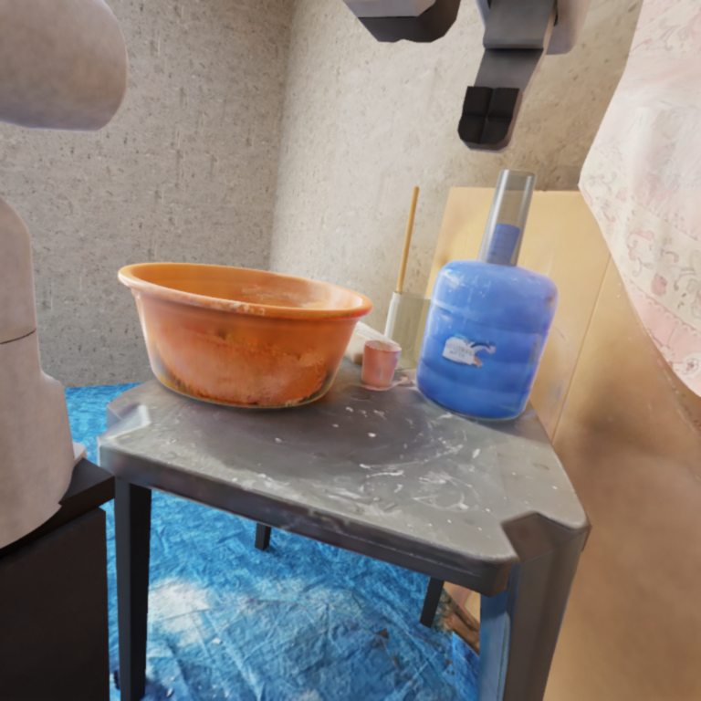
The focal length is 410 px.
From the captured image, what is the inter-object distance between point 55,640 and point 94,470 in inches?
5.42

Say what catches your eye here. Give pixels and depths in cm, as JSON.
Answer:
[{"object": "pink cup", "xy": [377, 367], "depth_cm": 85.8}, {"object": "orange basin", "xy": [308, 340], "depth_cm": 64.0}, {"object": "blue water jug", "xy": [487, 338], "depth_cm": 74.1}, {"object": "clear cup", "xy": [512, 207], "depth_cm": 73.9}]

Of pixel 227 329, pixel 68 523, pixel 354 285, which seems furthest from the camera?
pixel 354 285

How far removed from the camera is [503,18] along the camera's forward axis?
0.467ft

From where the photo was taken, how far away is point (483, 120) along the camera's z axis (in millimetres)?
142

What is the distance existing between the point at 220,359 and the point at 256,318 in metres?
0.093

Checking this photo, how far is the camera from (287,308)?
0.584 m

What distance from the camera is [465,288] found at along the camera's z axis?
2.450ft

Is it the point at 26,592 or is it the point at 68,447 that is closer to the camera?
the point at 26,592

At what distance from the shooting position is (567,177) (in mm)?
1008

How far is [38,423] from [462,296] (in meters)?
0.646

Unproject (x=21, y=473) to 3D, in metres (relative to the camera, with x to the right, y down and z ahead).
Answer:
(-0.234, 0.087, 0.289)

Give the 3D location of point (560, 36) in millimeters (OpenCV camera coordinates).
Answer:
(80, -120, 155)

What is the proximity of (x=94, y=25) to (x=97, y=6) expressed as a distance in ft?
0.059

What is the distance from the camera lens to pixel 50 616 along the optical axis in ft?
1.080

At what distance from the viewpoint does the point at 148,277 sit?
0.779 m

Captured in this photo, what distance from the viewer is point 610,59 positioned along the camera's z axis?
3.018 ft

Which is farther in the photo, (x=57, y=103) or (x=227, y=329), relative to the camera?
(x=227, y=329)
